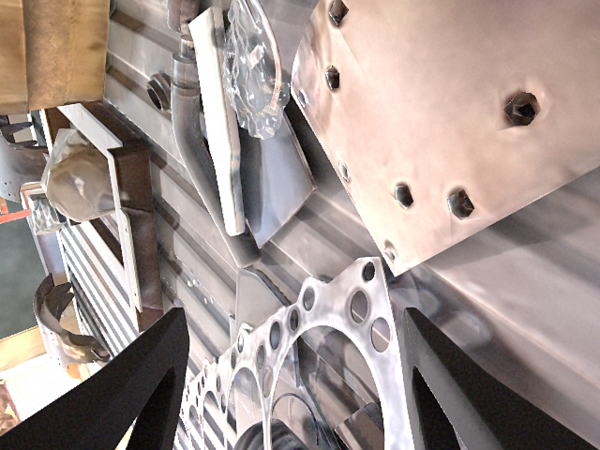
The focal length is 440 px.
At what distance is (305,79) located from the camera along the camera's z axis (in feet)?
0.92

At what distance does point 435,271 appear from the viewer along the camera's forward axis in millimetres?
283

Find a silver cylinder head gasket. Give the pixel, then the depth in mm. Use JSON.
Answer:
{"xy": [385, 363], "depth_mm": 279}

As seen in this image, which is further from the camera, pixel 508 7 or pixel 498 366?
pixel 498 366

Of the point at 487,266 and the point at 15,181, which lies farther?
the point at 15,181

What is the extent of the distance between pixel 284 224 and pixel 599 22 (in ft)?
0.85

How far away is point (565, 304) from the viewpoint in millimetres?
223

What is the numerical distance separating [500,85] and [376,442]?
0.972 feet

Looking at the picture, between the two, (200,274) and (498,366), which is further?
(200,274)

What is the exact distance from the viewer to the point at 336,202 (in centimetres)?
33.6

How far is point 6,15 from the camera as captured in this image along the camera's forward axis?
48.6cm

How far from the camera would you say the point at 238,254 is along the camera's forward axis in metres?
0.43

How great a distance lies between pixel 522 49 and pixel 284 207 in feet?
0.75

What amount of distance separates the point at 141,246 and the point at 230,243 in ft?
0.97

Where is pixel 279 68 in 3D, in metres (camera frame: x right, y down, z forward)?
(-0.012, -0.092, 0.262)

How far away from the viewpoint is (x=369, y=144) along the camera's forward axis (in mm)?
247

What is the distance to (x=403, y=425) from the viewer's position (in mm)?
258

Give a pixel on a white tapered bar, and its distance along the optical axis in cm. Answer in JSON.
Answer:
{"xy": [227, 131], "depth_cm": 38.0}

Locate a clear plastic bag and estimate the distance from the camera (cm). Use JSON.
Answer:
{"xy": [263, 56], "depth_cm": 26.3}

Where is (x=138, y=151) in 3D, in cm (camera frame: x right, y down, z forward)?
(-21.6, -9.8, 59.4)
